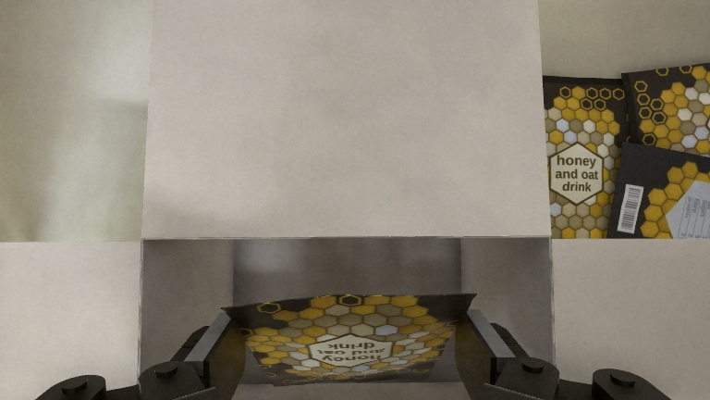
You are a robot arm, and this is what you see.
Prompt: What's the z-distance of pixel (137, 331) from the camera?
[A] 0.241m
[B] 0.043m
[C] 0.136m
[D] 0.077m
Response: [C] 0.136m

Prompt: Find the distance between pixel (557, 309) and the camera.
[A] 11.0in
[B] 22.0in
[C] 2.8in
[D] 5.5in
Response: [D] 5.5in

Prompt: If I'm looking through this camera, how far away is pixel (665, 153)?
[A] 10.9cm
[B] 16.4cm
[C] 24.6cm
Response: [C] 24.6cm

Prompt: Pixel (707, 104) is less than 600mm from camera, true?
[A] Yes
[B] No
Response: [A] Yes

